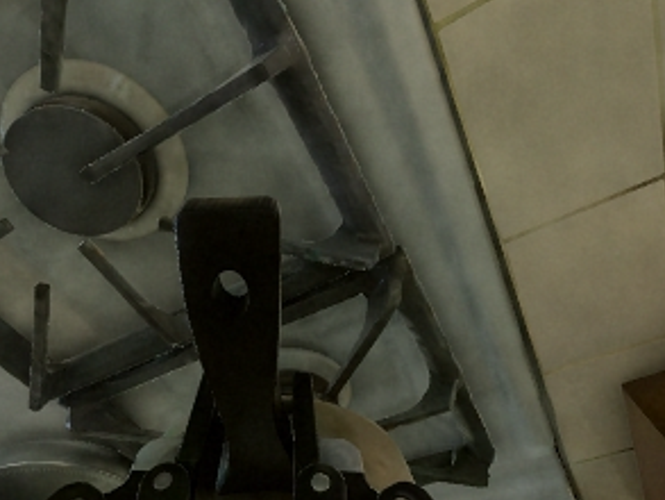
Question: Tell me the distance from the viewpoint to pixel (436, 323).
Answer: Approximately 0.248 metres.

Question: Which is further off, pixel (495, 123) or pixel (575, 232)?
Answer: Pixel (575, 232).

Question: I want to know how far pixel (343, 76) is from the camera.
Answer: Approximately 0.180 metres.

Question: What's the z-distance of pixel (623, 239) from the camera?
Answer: Approximately 0.226 metres.

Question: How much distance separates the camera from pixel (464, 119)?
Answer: Approximately 0.188 metres.

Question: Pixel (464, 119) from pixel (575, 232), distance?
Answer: Approximately 0.090 metres.

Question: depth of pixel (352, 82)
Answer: Approximately 0.182 metres.

